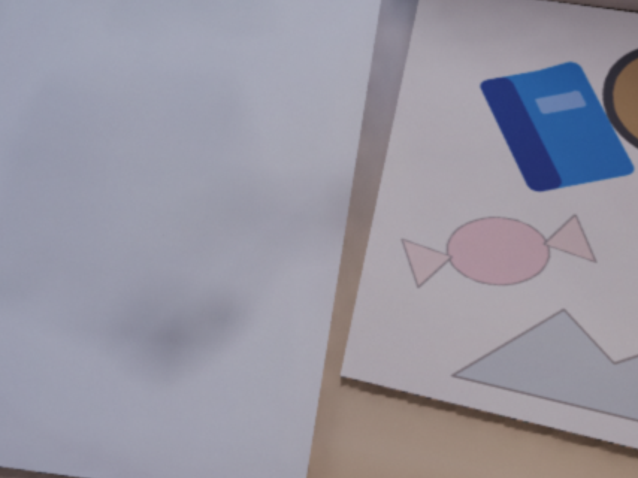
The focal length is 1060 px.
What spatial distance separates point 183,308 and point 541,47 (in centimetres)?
14.2

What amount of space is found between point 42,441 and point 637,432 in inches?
6.08

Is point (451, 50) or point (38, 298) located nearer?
point (38, 298)

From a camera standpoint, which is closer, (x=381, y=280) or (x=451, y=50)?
(x=381, y=280)

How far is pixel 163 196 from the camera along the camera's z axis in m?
0.310

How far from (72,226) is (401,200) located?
0.313ft

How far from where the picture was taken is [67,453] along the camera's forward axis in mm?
270

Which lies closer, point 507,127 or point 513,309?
point 513,309

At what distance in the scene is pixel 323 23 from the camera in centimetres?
34.4

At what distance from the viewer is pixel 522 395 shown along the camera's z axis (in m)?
0.278

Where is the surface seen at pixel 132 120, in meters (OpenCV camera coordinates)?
(-0.057, -0.036, 0.324)

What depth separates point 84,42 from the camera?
13.39 inches

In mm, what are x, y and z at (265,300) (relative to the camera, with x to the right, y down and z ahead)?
(-15, 17, 293)

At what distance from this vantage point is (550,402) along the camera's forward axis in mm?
277

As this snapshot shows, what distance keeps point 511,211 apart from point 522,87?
0.045 meters

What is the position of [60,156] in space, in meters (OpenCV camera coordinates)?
(-0.078, -0.025, 0.318)

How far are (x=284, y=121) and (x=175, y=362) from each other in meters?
0.085

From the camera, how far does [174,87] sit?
0.331 metres

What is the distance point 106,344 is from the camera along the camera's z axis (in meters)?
0.286

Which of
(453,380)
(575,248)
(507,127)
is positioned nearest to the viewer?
(453,380)

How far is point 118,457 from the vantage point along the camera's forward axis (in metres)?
0.269

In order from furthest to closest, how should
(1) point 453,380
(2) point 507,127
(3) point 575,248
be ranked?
(2) point 507,127, (3) point 575,248, (1) point 453,380

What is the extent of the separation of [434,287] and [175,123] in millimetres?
94
